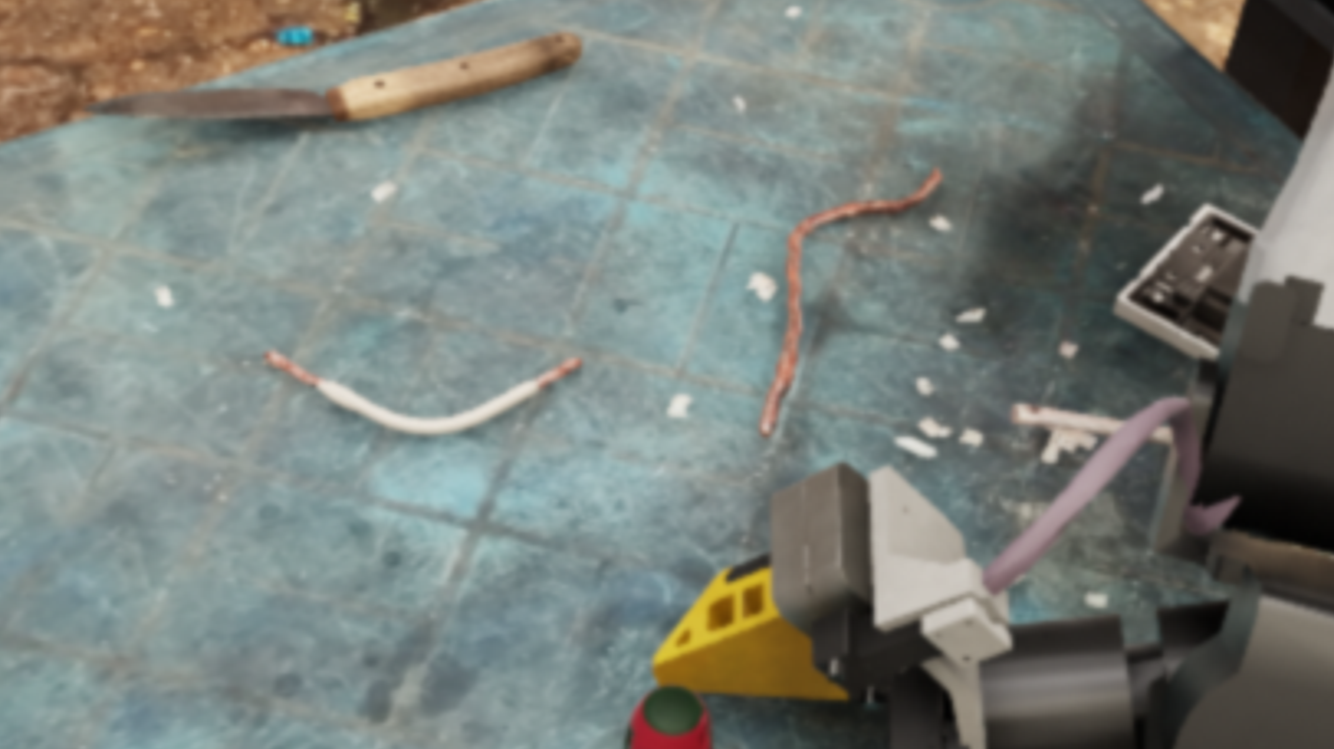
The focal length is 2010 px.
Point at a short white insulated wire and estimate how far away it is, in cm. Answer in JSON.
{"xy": [576, 363], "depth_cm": 74.1}
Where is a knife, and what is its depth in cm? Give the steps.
Position in the image: (517, 60)
Opposite edges: (170, 118), (581, 59)
Size in the image = √((581 - 170)² + (118 - 59)²) = 415 px
Real size ≈ 17.2 cm
Distance = focal length × real size / size in the image = 2010 × 17.2 / 415 = 83.3 cm
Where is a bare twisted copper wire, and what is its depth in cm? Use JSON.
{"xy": [872, 205], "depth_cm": 80.1}
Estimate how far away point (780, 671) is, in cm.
63.0
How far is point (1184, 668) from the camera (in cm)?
53.4
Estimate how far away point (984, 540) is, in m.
0.705
